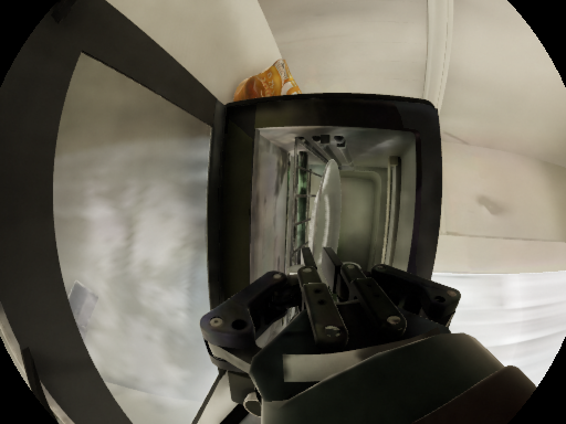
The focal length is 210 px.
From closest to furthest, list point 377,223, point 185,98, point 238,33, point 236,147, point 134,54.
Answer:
point 134,54 < point 185,98 < point 236,147 < point 238,33 < point 377,223

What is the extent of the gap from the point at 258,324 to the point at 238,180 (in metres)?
0.118

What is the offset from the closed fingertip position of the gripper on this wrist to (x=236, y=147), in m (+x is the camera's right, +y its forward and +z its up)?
(-0.067, 0.008, 0.094)

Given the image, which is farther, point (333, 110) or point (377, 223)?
point (377, 223)

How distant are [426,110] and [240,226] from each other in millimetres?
184

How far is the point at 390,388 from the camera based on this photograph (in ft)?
0.083

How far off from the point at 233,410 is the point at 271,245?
285 millimetres

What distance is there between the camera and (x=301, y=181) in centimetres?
26.1

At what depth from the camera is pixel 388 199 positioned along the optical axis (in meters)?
0.232

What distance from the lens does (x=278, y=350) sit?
0.209ft

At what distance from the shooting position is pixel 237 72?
0.211 m

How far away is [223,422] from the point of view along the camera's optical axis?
0.649ft

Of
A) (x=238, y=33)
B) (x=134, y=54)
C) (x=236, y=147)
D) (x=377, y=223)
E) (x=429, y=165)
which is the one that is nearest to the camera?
(x=134, y=54)

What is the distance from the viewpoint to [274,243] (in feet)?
0.826

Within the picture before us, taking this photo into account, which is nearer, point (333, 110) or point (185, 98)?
point (185, 98)

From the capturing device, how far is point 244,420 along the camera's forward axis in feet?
0.682

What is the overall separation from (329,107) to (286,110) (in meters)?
0.035

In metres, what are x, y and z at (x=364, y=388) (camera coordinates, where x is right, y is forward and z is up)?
(0.015, 0.028, -0.032)

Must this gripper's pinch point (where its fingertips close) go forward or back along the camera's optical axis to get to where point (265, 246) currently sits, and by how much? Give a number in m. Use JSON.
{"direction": "forward", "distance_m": 0.057}

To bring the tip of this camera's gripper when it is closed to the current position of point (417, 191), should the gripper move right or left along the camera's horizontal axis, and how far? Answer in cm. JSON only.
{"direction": "right", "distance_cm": 7.5}

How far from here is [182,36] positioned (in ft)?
0.424

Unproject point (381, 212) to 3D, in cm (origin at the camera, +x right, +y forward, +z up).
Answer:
(16.1, 32.2, -0.1)

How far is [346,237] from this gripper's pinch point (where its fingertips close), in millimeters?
222

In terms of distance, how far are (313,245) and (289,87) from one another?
0.867ft

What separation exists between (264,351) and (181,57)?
0.699 ft

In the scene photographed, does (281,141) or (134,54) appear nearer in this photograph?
(134,54)

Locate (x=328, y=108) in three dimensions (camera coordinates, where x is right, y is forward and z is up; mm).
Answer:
(36, 152, 82)
